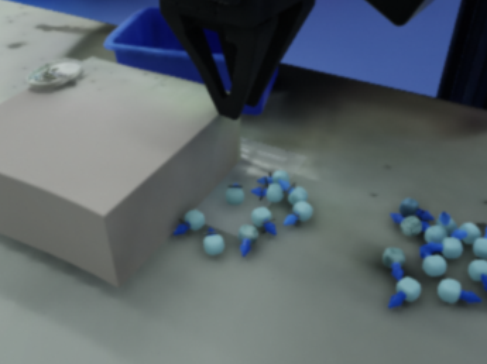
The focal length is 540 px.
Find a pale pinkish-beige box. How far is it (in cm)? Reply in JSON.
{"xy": [64, 182], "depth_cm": 30.3}
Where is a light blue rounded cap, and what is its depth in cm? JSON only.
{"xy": [455, 292], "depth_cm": 30.1}
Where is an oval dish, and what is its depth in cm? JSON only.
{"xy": [64, 67], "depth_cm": 41.3}
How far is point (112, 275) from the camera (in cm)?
31.3
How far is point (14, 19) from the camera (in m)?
0.66
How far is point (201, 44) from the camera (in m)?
0.31
